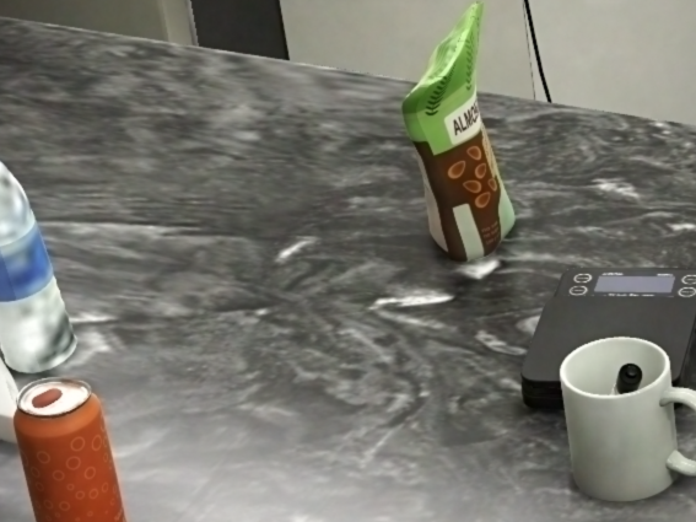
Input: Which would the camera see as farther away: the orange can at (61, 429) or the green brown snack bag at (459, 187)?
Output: the green brown snack bag
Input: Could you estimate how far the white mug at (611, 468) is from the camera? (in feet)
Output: about 7.3 feet
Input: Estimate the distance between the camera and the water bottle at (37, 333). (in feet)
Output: about 8.2 feet
